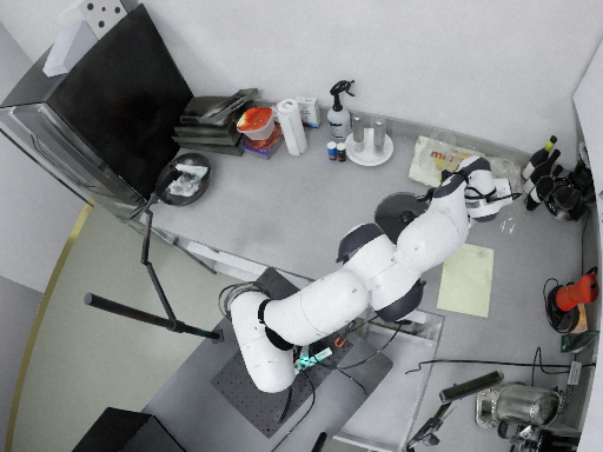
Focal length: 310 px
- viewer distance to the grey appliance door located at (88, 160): 109.4 centimeters.
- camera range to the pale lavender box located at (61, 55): 83.8 centimeters.
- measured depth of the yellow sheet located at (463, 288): 104.6 centimeters.
